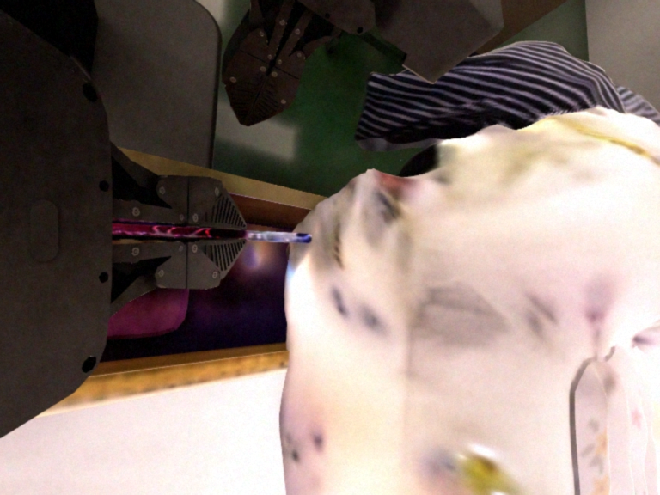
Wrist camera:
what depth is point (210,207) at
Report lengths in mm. 149 mm
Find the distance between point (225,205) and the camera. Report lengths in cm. 16.9 cm
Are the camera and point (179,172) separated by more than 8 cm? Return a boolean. true
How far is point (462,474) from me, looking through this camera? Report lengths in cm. 15.8 cm
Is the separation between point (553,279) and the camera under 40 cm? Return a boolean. true
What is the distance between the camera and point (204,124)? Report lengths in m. 0.566 m
